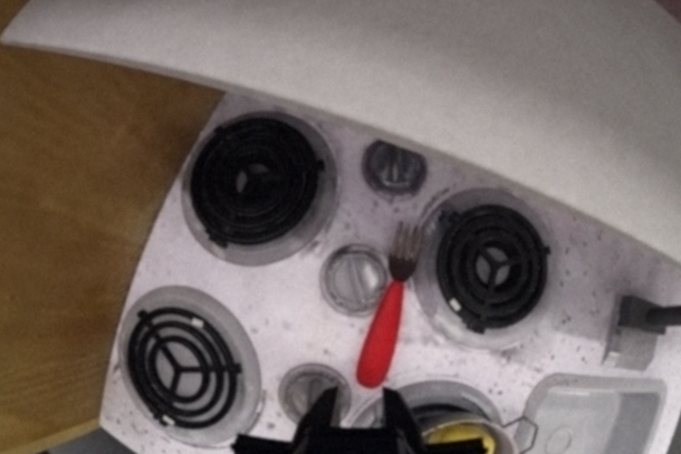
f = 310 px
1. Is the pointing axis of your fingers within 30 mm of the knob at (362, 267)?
no
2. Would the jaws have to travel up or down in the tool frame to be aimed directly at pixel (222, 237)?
Shift up.
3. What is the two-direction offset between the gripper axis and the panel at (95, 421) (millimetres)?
Go 248 mm left and 97 mm down.
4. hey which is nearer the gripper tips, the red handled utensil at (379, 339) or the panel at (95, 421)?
It would be the red handled utensil.
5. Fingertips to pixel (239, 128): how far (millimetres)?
approx 223 mm
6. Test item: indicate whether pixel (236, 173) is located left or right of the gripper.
Left, I think.
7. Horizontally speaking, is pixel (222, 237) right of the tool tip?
no
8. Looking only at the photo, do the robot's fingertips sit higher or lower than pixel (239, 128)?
In the photo, the robot's fingertips appear lower than pixel (239, 128).
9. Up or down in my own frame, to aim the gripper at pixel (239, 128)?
Shift up.
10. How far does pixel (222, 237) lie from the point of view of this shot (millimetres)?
Somewhere near 212 mm.
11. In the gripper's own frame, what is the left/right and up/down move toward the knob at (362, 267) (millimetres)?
Shift 1 mm left and 60 mm up.
